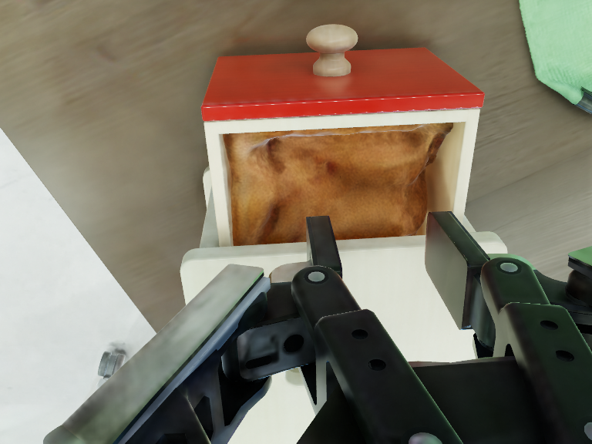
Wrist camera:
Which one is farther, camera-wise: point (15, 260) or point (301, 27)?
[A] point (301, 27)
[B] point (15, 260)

[B]

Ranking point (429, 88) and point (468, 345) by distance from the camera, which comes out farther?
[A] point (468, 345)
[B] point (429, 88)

[A]

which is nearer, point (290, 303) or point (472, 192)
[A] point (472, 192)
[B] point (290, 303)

[B]

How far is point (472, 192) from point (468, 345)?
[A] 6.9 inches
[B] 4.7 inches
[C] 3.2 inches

[B]

